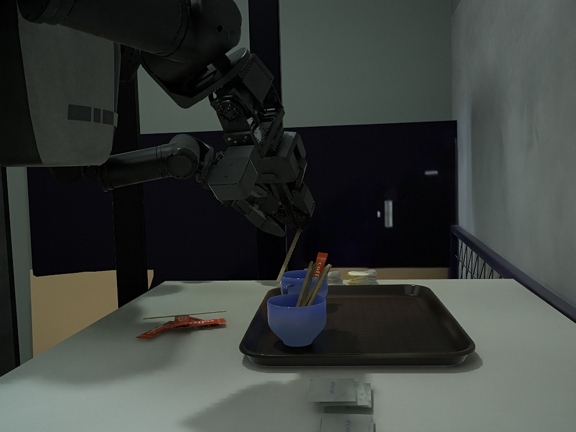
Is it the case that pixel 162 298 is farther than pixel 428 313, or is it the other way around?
pixel 162 298

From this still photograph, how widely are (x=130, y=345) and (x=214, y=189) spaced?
1.020 feet

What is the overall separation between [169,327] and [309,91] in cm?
182.2

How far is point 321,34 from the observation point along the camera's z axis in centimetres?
249.4

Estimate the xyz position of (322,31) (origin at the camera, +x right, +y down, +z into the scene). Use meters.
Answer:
(0.154, -0.835, 2.492)

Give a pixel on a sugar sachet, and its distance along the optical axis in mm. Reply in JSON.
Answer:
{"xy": [322, 387], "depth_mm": 591}

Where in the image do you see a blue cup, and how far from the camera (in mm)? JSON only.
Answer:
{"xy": [300, 333], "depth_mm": 760}

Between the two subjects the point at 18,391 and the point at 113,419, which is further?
the point at 18,391

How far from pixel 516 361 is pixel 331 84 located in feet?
6.46

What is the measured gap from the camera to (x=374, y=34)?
246.5cm

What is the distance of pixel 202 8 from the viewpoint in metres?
0.60

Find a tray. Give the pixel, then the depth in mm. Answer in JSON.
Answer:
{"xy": [364, 315], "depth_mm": 938}

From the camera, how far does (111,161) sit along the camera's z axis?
126.2 centimetres

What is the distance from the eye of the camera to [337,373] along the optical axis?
68.1 cm

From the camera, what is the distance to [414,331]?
83.8 cm

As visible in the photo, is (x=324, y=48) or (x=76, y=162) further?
(x=324, y=48)

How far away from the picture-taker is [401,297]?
106.0 cm

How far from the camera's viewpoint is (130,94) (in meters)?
2.00

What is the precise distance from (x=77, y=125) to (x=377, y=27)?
6.119ft

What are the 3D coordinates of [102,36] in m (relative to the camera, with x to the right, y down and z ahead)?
(-0.192, -0.186, 0.570)
